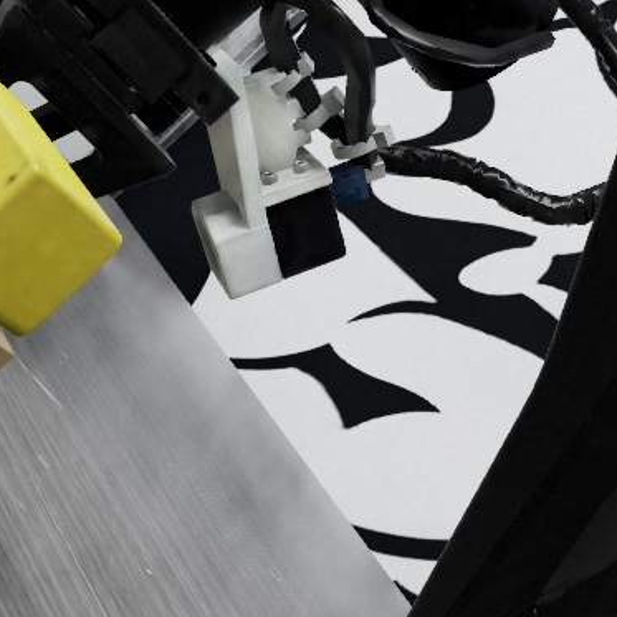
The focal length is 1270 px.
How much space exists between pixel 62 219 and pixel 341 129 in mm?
226

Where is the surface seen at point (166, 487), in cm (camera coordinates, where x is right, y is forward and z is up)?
(-5.0, 44.7, -6.2)

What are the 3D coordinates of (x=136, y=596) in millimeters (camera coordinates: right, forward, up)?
(-45, 338, -76)

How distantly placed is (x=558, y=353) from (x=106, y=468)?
0.293m

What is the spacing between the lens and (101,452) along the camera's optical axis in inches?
16.27

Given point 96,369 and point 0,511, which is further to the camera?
point 96,369

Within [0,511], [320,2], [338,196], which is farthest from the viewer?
[338,196]

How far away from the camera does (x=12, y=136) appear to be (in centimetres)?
23.1

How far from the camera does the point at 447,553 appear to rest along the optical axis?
0.134m

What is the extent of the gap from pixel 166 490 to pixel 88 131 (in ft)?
0.454

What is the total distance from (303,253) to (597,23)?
143 mm

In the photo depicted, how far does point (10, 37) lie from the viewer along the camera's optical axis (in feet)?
1.146

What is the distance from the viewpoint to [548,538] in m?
0.131

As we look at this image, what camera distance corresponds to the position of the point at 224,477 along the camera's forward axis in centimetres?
53.7

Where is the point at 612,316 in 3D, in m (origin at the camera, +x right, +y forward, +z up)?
(0.029, 0.124, -0.001)

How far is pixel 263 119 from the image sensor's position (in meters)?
0.430

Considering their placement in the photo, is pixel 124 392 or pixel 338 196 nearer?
pixel 338 196

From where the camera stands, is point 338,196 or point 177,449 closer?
point 338,196

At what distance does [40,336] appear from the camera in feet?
1.515

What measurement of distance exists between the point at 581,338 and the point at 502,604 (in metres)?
0.029

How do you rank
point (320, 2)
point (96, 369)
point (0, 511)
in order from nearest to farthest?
point (0, 511), point (320, 2), point (96, 369)

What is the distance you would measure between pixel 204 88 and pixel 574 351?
259 mm

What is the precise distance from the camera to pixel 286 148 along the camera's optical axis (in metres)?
0.436
